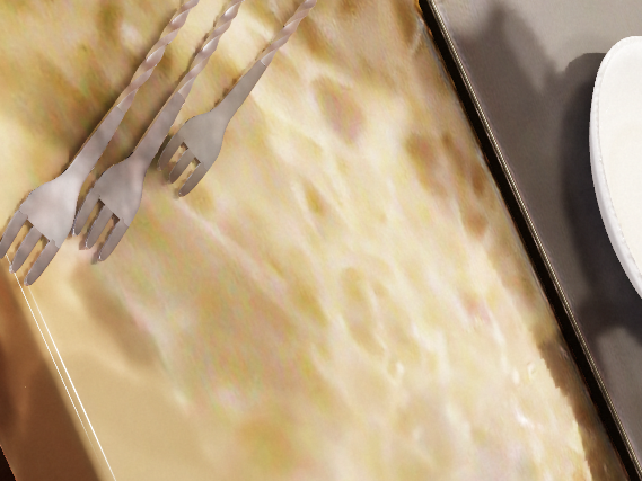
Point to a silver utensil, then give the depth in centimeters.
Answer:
(122, 185), 39.6 centimeters

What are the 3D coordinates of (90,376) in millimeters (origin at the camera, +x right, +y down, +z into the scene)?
(-63, 38, 369)

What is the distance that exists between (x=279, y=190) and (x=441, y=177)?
0.097 metres

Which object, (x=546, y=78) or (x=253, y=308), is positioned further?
(x=546, y=78)

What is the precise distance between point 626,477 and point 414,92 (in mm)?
184

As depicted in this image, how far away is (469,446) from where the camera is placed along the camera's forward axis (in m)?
0.488

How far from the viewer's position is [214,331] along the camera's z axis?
16.13 inches

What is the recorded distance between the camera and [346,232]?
0.473m

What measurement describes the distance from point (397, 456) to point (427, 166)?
12.3 cm

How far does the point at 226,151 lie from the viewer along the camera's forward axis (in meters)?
0.439

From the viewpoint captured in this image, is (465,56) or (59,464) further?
(465,56)

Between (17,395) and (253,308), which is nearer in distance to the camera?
(17,395)

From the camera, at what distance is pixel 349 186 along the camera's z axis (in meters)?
0.482

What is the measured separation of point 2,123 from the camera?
0.373 metres

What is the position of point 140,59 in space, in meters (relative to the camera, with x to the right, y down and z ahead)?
(-0.056, -0.057, 0.422)

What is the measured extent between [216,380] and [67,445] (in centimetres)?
5.5

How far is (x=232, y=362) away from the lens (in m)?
0.411

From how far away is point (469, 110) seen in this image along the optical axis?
55.4 centimetres
